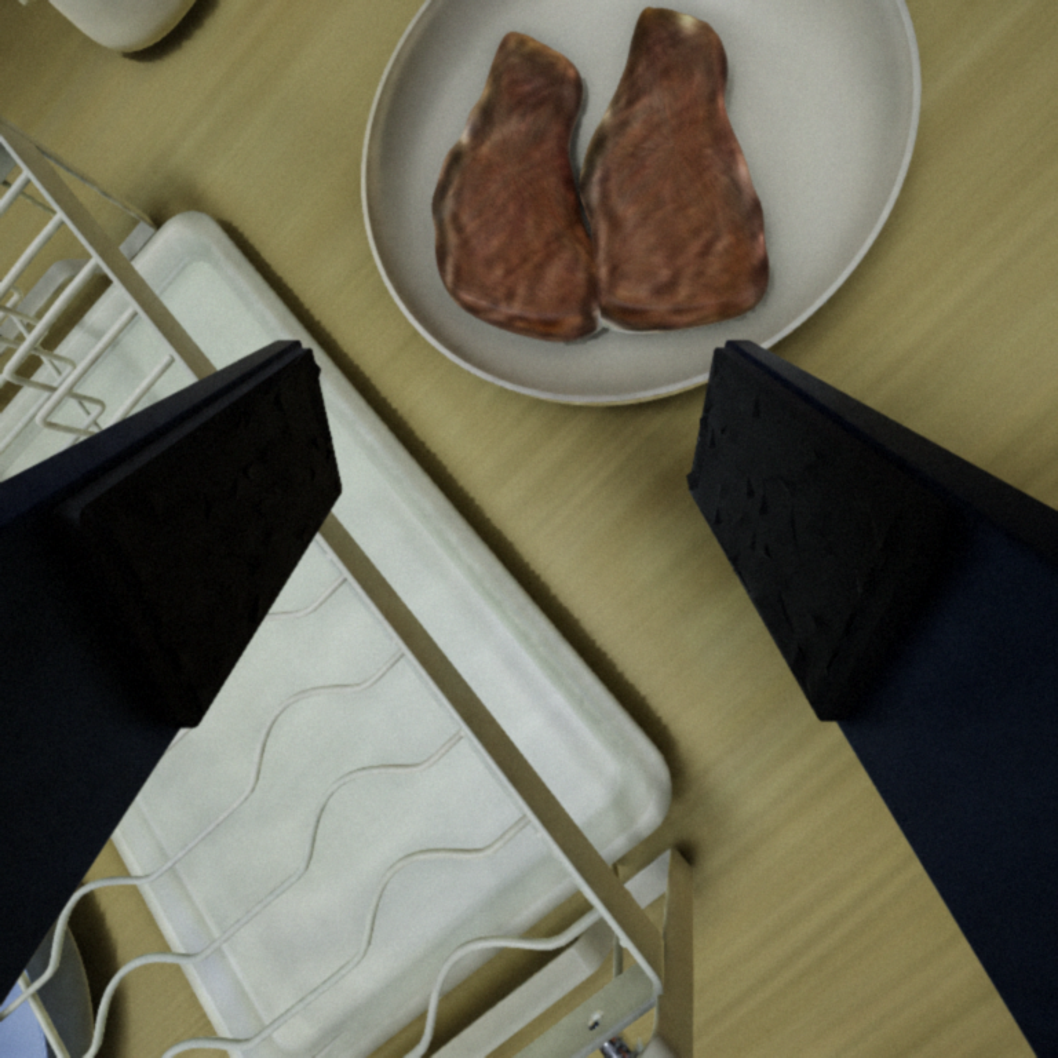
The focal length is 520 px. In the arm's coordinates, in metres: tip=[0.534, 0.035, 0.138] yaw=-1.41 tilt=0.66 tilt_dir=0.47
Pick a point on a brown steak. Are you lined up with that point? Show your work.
Brown steak: pixel (667, 218)
Where the gripper would land if lowered vertically: (596, 506)
Error right in the image ≈ 0.031 m
Error up in the image ≈ 0.110 m
Image right, in the arm's axes = (cos(yaw), sin(yaw)) = (cos(-1.41), sin(-1.41)) = (0.160, -0.987)
Image up, in the arm's axes = (-sin(yaw), cos(yaw)) = (0.987, 0.160)
Move = error right * image right + error up * image up = 0.031 * (0.160, -0.987) + 0.110 * (0.987, 0.160) = (0.114, -0.013) m
New position = tip + move = (0.534, 0.035) + (0.114, -0.013) = (0.648, 0.022) m
Length of the move = sqrt(0.114^2 + (-0.013)^2) = 0.115 m
Lined up (within 0.02 m)? 0.115 >= 0.02, so no
